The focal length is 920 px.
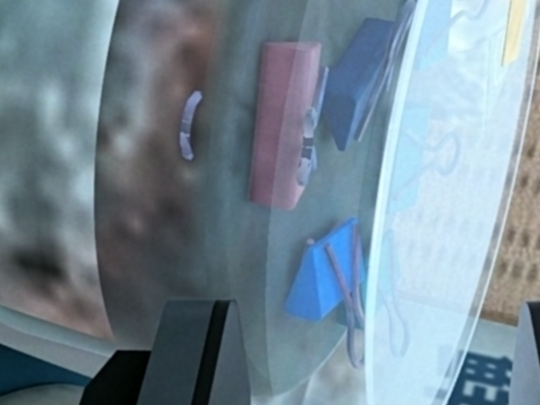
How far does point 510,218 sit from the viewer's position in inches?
23.34

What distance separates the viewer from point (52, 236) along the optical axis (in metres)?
0.111

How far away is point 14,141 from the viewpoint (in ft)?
0.358

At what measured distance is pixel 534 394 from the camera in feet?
0.293

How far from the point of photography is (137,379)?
0.095 metres

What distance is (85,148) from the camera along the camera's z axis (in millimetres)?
105

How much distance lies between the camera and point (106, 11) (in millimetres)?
103

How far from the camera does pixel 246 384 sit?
0.107m

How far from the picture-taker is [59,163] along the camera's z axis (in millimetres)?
107
